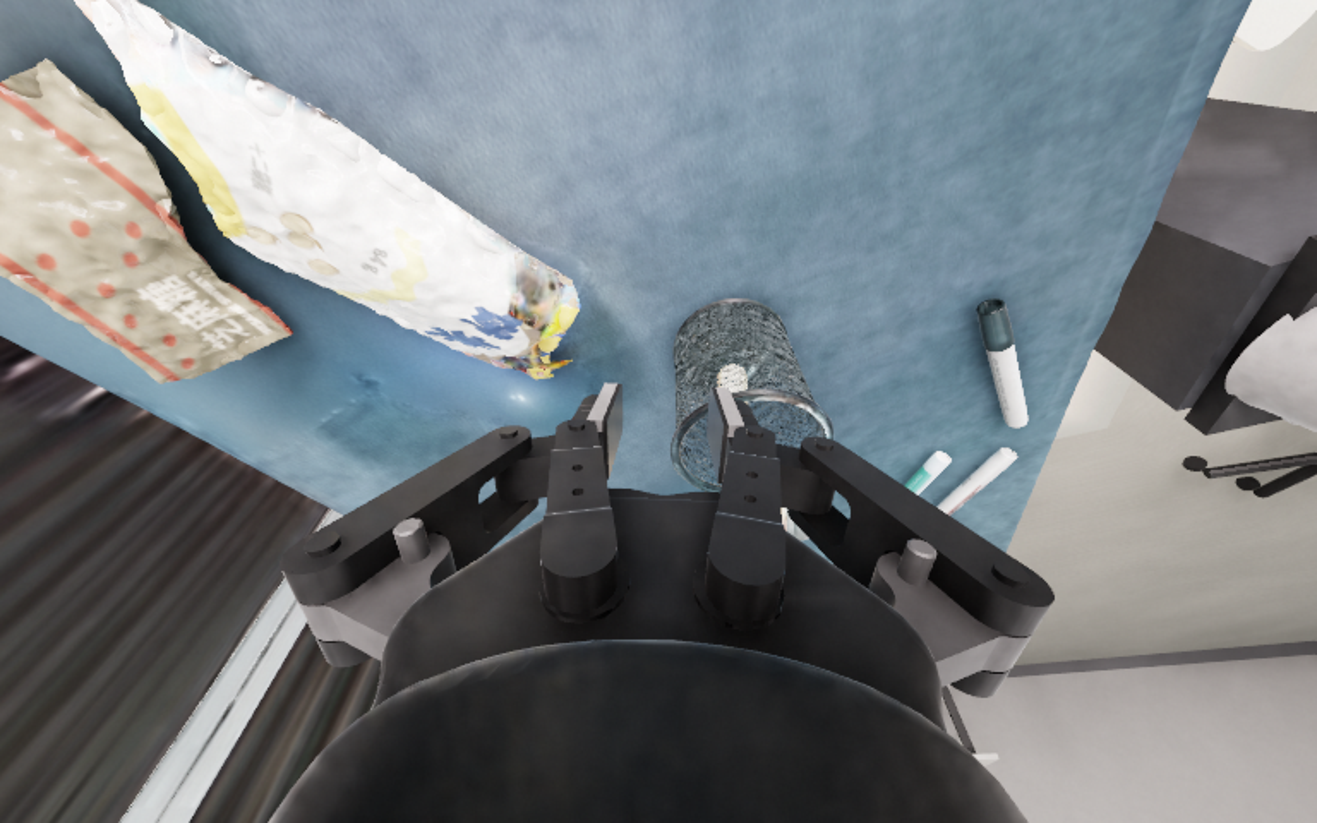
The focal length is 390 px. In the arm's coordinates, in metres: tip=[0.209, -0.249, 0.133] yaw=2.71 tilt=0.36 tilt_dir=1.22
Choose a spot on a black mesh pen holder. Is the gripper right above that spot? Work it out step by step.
Black mesh pen holder: pixel (726, 331)
Going straight down, the gripper lands at: (664, 270)
Gap right in the picture ≈ 0.038 m
Gap up in the picture ≈ -0.020 m
Picture right, in the arm's axes = (cos(yaw), sin(yaw)) = (cos(2.71), sin(2.71)) = (-0.908, 0.418)
Picture up, in the arm's axes = (-sin(yaw), cos(yaw)) = (-0.418, -0.908)
Move = gap right × picture right + gap up × picture up = 0.038 × (-0.908, 0.418) + (-0.020) × (-0.418, -0.908) = (-0.026, 0.034) m
Goal = tip + move = (0.209, -0.249) + (-0.026, 0.034) = (0.183, -0.215) m
Distance to move = √((-0.026)² + 0.034²) = 0.043 m
Lined up (within 0.02 m)? 0.043 ≥ 0.02, so no
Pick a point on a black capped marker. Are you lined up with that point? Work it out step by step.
Black capped marker: pixel (1012, 390)
Going straight down, the gripper lands at: (664, 270)
Gap right in the picture ≈ 0.263 m
Gap up in the picture ≈ -0.081 m
Picture right, in the arm's axes = (cos(yaw), sin(yaw)) = (cos(2.71), sin(2.71)) = (-0.908, 0.418)
Picture up, in the arm's axes = (-sin(yaw), cos(yaw)) = (-0.418, -0.908)
Move = gap right × picture right + gap up × picture up = 0.263 × (-0.908, 0.418) + (-0.081) × (-0.418, -0.908) = (-0.205, 0.183) m
Goal = tip + move = (0.209, -0.249) + (-0.205, 0.183) = (0.004, -0.066) m
Distance to move = √((-0.205)² + 0.183²) = 0.275 m
Lined up (within 0.02 m)? 0.275 ≥ 0.02, so no
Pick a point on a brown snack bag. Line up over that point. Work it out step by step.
Brown snack bag: pixel (54, 174)
Going straight down, the gripper lands at: (664, 270)
Gap right in the picture ≈ -0.296 m
Gap up in the picture ≈ 0.055 m
Picture right, in the arm's axes = (cos(yaw), sin(yaw)) = (cos(2.71), sin(2.71)) = (-0.908, 0.418)
Picture up, in the arm's axes = (-sin(yaw), cos(yaw)) = (-0.418, -0.908)
Move = gap right × picture right + gap up × picture up = -0.296 × (-0.908, 0.418) + 0.055 × (-0.418, -0.908) = (0.246, -0.174) m
Goal = tip + move = (0.209, -0.249) + (0.246, -0.174) = (0.455, -0.423) m
Distance to move = √(0.246² + (-0.174)²) = 0.301 m
Lined up before moving (within 0.02 m)? 0.301 ≥ 0.02, so no
